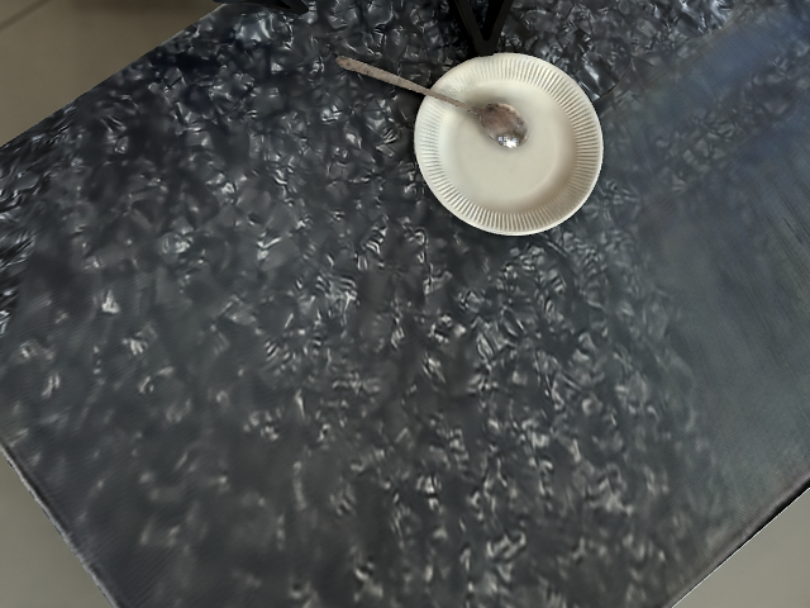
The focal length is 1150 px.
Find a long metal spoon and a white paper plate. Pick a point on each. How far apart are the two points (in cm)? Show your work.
Long metal spoon: at (510, 119), depth ≈ 110.1 cm
White paper plate: at (475, 190), depth ≈ 110.0 cm
Offset across the image ≈ 7.6 cm
Depth offset = 110.1 - 110.0 = 0.1 cm
Distance = √(offset across the image² + depth offset²) = √(7.6² + 0.1²) = 7.6 cm
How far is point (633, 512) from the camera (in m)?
1.056
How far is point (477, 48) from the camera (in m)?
1.100
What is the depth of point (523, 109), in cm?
112.4
